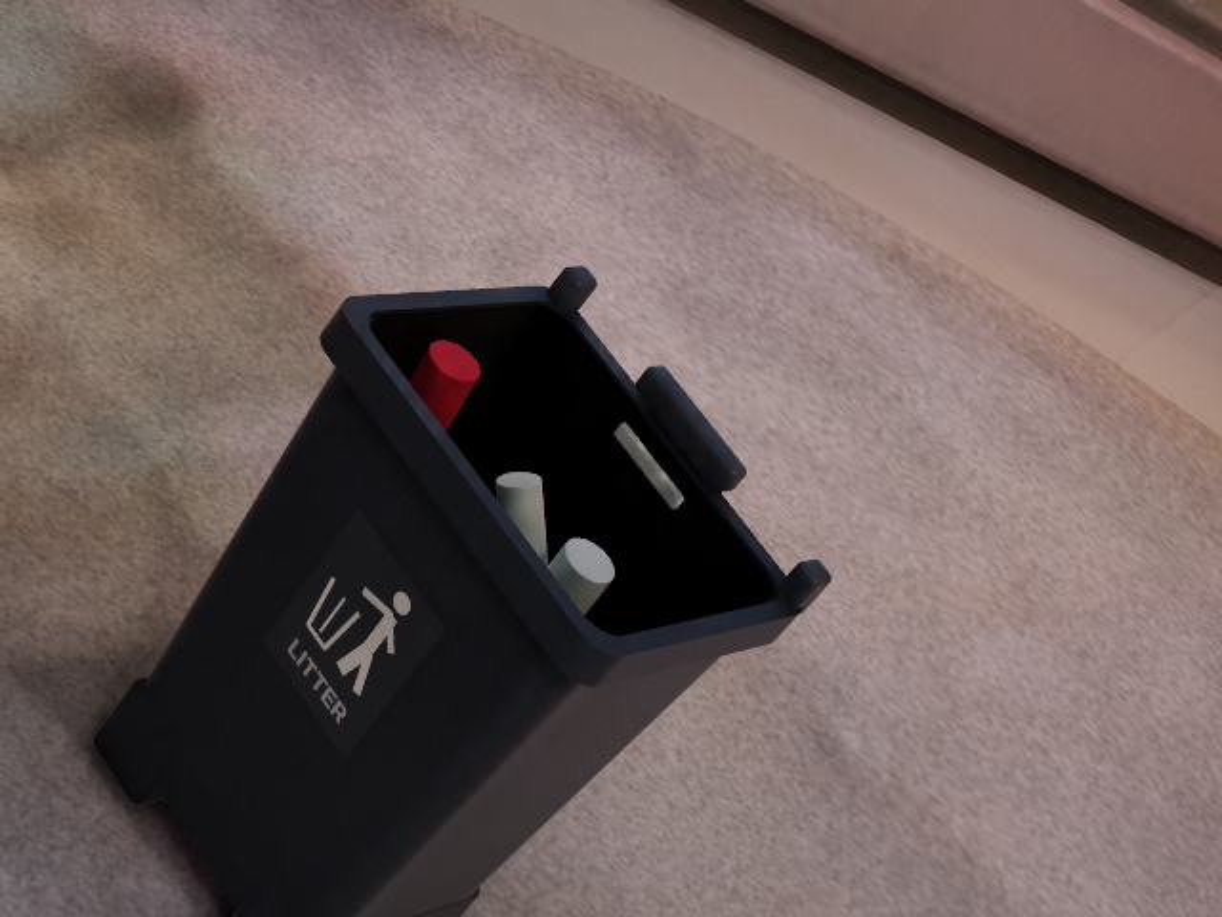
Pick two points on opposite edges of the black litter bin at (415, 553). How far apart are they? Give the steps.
Real size ≈ 36.2 cm
Edge pixels: (172, 810), (670, 373)
Size in the image = √((670 − 172)² + (810 − 373)²) = 663 px
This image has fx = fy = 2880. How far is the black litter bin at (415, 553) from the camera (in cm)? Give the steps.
Depth = focal length × real size / size in the image = 2880 × 36.2 / 663 = 157.2 cm
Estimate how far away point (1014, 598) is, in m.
2.428
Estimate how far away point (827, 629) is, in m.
2.203
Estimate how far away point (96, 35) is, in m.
2.181
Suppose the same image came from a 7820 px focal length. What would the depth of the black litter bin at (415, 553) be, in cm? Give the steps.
Depth = focal length × real size / size in the image = 7820 × 36.2 / 663 = 427.0 cm
